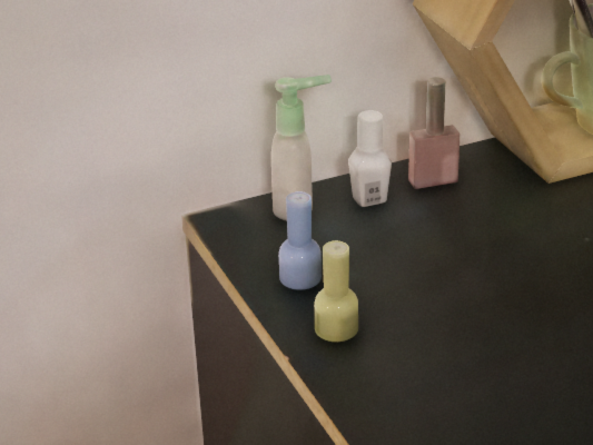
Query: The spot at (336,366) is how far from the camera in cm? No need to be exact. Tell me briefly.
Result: 100 centimeters.
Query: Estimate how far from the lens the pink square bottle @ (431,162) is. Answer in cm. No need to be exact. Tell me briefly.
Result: Somewhere near 118 centimeters.
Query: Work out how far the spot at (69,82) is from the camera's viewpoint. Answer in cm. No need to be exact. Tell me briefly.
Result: Around 109 centimeters.
